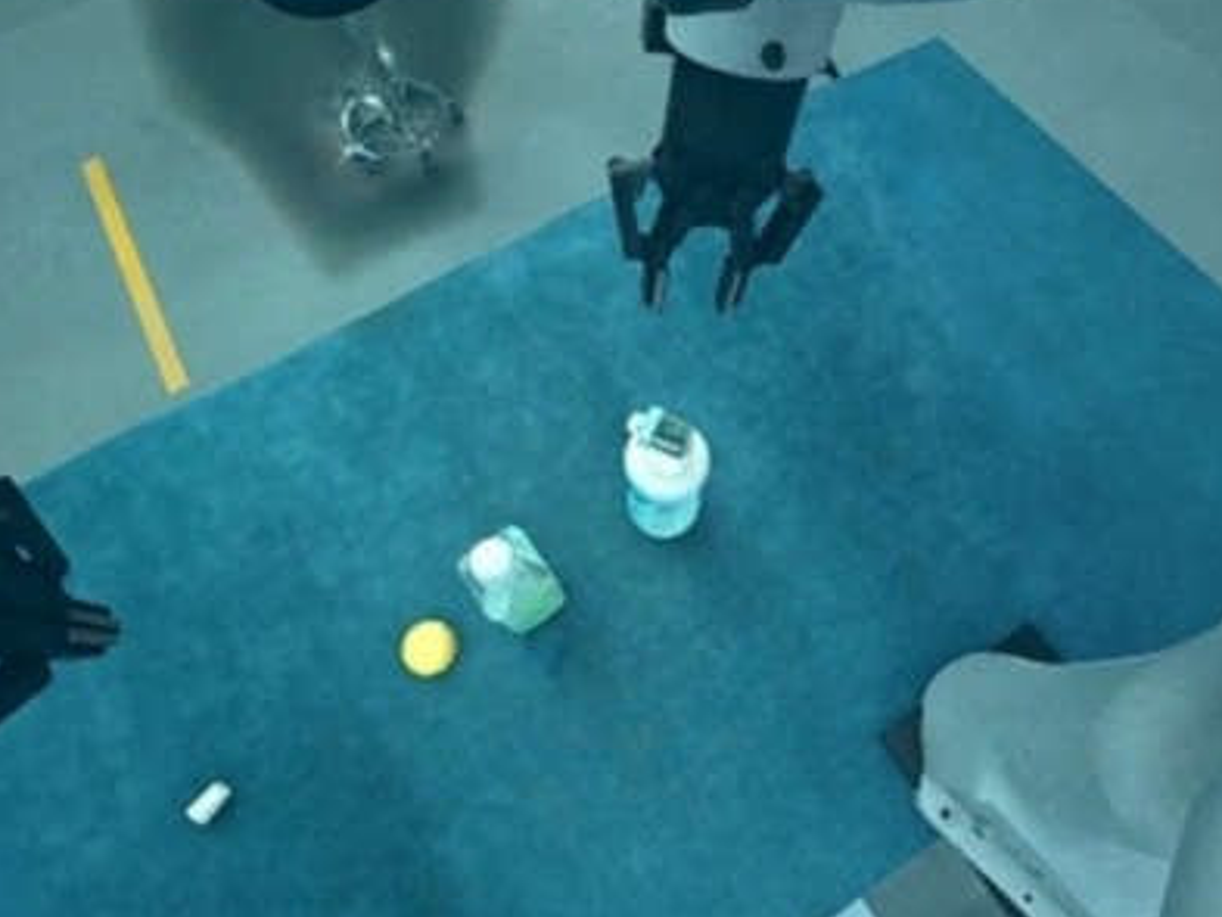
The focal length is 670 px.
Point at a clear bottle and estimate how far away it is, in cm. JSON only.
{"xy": [533, 592], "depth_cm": 50.0}
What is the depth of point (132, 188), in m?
1.743
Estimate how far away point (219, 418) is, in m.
0.684
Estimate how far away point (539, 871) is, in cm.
53.9
